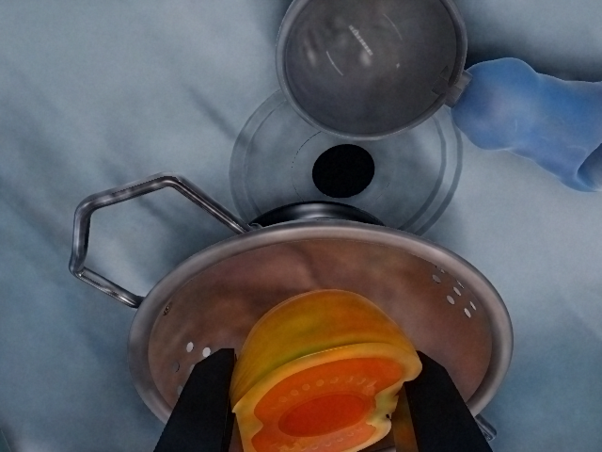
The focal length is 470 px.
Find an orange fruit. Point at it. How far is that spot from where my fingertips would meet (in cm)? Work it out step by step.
Where the fingertips would meet: at (319, 377), depth: about 13.0 cm
Orange fruit: at (320, 379), depth: about 10.6 cm
Forward = object depth - fingertip depth = 10.6 - 13.0 = -2.4 cm
Right of the fingertips: about -0.1 cm
Down from the fingertips: about -0.7 cm
Distance = sqrt(forward^2 + right^2 + down^2) = sqrt((-2.4)^2 + (-0.1)^2 + (-0.7)^2) = 2.5 cm
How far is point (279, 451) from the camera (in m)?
0.130
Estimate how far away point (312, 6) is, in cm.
9.8
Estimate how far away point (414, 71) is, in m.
0.109
